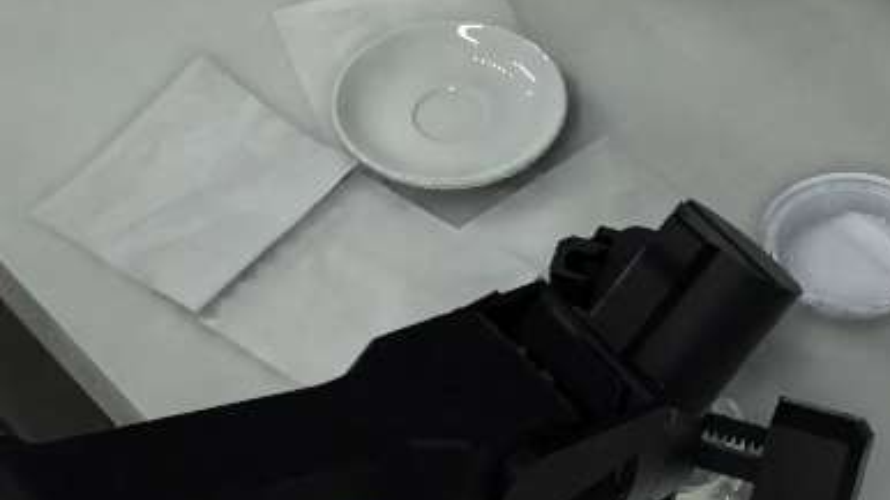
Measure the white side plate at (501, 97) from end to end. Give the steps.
Real span: about 12.1 cm
Endpoints: (332, 103), (566, 103)
Span in pixels = 566 - 332 = 234 px
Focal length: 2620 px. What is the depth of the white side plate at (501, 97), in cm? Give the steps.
Distance = focal length * real span / span in pixels = 2620 * 12.1 / 234 = 135.5 cm
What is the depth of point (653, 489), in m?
1.009
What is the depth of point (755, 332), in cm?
95.7
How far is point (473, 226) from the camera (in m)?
1.311
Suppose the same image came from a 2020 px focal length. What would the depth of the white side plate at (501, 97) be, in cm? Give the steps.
Distance = focal length * real span / span in pixels = 2020 * 12.1 / 234 = 104.5 cm
